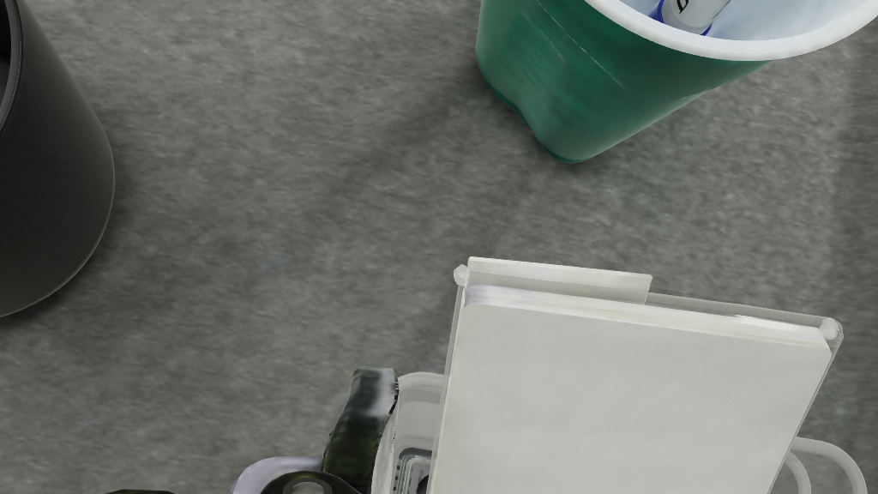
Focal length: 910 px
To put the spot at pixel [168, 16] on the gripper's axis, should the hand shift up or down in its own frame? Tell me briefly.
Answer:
Move the gripper up.
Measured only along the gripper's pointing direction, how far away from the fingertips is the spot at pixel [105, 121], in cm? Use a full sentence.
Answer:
Along the tool axis, the spot at pixel [105, 121] sits beyond the tool tip by 12 centimetres.
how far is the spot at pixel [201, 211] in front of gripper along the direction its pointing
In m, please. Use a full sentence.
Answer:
The along-axis distance from the fingertips to the spot at pixel [201, 211] works out to 0.12 metres.
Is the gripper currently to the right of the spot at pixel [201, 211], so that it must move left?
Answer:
Yes
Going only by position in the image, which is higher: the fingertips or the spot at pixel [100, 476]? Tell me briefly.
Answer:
In the image, the fingertips appear higher than the spot at pixel [100, 476].
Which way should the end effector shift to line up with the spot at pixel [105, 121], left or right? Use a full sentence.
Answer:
To line up with the spot at pixel [105, 121], the gripper must shift left.
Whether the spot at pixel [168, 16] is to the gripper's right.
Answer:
No
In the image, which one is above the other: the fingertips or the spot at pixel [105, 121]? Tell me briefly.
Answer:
The spot at pixel [105, 121] appears above the fingertips in the image.
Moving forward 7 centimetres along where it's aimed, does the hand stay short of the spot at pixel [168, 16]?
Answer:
Yes
